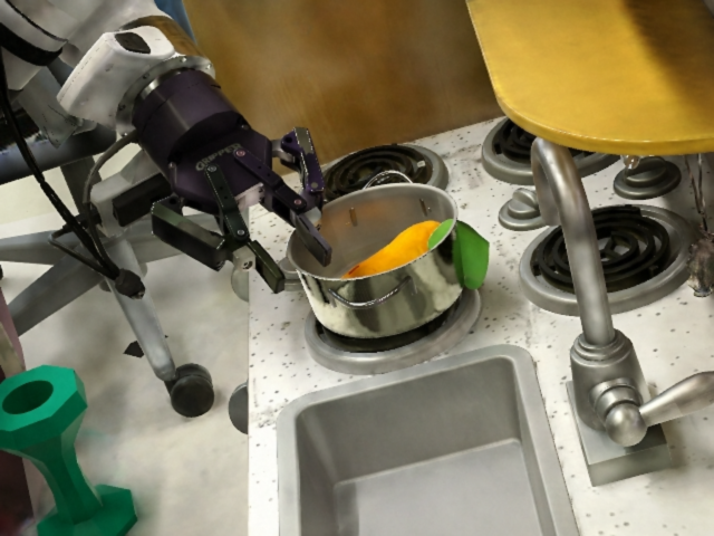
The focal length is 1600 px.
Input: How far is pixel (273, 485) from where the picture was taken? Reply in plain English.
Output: Around 107.5cm.
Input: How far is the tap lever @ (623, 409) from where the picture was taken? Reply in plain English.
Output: Around 95.7cm.
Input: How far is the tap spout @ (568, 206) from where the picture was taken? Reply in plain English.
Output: Around 93.7cm.
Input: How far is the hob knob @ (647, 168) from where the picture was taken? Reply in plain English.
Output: Around 126.3cm.
